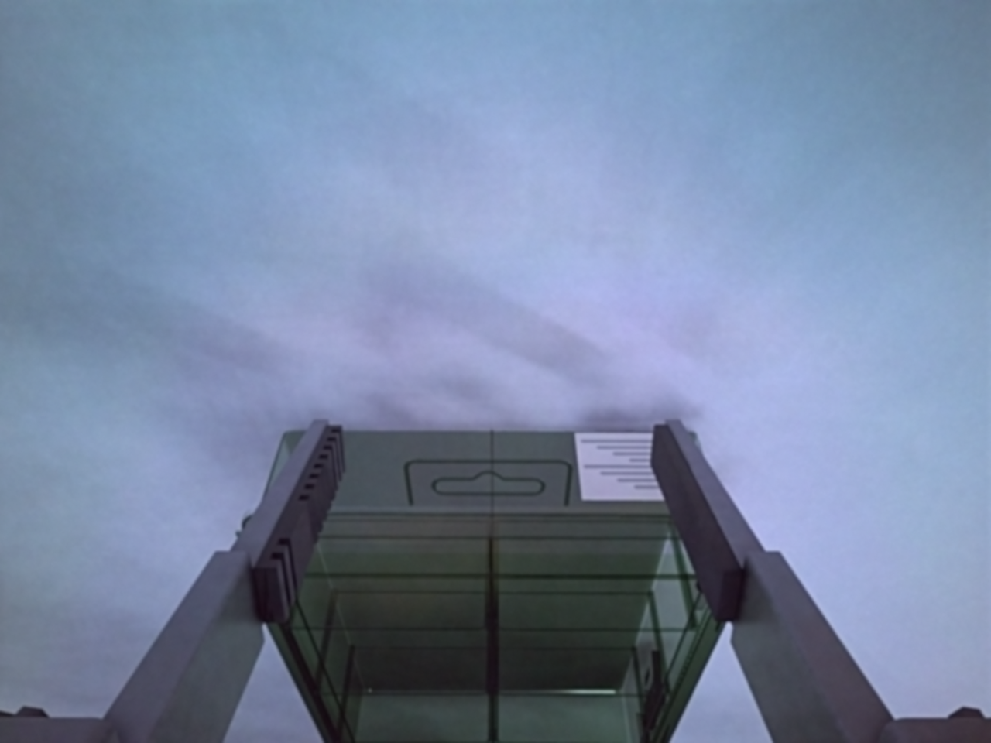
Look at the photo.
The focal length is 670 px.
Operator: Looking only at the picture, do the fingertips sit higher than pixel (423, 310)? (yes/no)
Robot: no
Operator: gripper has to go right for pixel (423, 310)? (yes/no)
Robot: no
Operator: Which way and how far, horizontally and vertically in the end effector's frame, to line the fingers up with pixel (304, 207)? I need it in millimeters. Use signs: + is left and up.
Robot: (+44, +55)
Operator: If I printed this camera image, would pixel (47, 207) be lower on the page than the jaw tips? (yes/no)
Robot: no
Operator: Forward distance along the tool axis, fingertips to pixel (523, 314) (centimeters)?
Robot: 2.2
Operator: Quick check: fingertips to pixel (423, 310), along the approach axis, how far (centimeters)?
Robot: 2.2
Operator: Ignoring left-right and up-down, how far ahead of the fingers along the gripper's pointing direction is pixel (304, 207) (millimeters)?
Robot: 12
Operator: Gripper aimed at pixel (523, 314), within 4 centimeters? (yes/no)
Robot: yes
